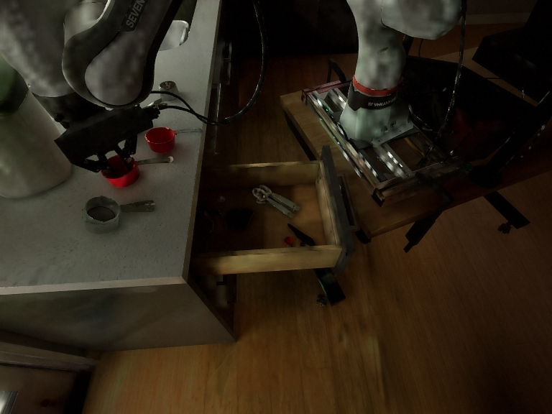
**Question:** What is the distance between the camera and the small metal measuring cup at x=108, y=213? Reply in plain English.
**Answer:** 0.551 m from the camera.

**Question:** In this picture, how far from the camera is the red measuring cup at x=157, y=141? Reply in plain English.
**Answer:** Maybe 0.689 m.

**Question:** Quick one: depth of the spot at pixel x=504, y=253? Reply in plain English.
**Answer:** It's 1.497 m away.

**Question:** What's the camera's distance to the open wooden drawer at x=327, y=200? Reply in plain English.
**Answer:** About 0.674 m.

**Question:** Of the two, the spot at pixel x=419, y=69 and the spot at pixel x=543, y=368, which is closest to the camera? Reply in plain English.
**Answer:** Pretty sure it's the spot at pixel x=419, y=69.

**Question:** How far is the spot at pixel x=512, y=348 from me, looking through this camera? Reply in plain English.
**Answer:** Maybe 1.238 m.

